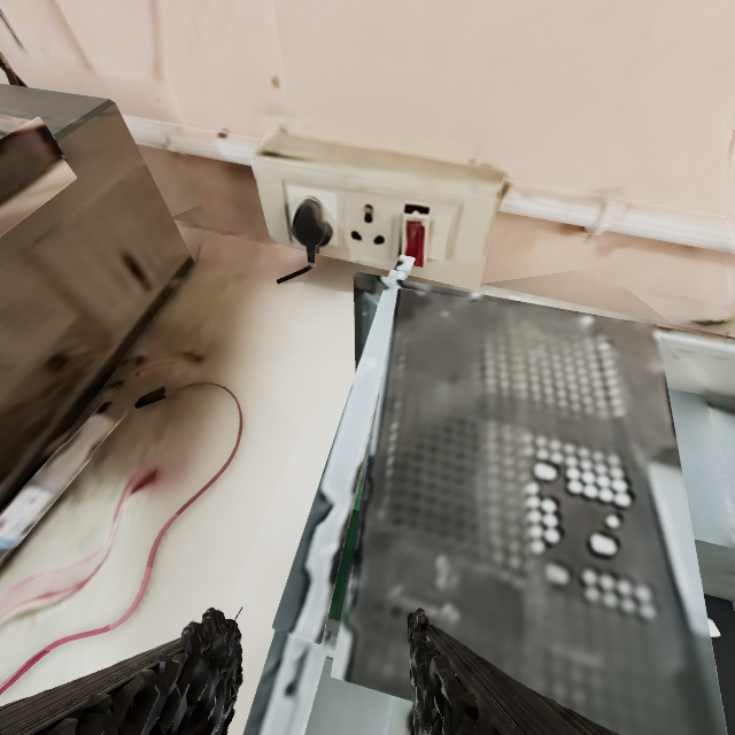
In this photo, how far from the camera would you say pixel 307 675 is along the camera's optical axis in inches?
4.10

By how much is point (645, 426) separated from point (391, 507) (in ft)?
0.37

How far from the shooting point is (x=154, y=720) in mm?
41

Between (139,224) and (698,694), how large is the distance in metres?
0.46

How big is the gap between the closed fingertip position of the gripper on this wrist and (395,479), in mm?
73

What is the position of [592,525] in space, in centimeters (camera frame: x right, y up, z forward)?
(8.4, -5.9, 12.7)

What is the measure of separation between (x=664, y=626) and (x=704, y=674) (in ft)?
0.05

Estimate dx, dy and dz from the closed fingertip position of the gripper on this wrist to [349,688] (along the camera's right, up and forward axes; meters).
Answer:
(0.002, -0.059, 0.057)

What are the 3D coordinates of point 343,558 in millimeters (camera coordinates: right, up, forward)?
(-16, -133, 239)

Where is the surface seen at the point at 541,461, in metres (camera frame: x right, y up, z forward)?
(0.070, -0.038, 0.139)

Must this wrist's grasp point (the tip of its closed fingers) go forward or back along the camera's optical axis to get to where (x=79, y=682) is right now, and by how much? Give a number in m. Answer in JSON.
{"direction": "back", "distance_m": 0.029}

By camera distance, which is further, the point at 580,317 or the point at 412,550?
the point at 580,317

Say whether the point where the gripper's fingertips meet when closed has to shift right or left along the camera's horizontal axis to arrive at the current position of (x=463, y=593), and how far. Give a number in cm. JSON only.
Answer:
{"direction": "right", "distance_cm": 4.1}

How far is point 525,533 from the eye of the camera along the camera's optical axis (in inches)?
4.97

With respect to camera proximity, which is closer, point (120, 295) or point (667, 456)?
point (667, 456)

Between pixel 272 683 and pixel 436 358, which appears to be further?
pixel 436 358

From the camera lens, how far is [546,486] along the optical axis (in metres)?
0.13

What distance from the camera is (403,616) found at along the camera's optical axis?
11.5 cm

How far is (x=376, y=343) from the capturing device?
166 millimetres

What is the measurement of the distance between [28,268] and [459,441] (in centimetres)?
31.0

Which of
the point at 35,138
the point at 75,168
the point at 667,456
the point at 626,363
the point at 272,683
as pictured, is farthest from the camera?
the point at 75,168

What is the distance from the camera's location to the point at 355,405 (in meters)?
0.15

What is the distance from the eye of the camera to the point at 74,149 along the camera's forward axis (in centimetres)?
25.6

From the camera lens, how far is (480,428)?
145 millimetres

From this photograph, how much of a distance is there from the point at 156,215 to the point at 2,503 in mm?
276

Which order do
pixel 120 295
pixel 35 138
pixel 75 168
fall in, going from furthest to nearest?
pixel 120 295 > pixel 75 168 > pixel 35 138

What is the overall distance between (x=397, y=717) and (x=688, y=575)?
0.370 ft
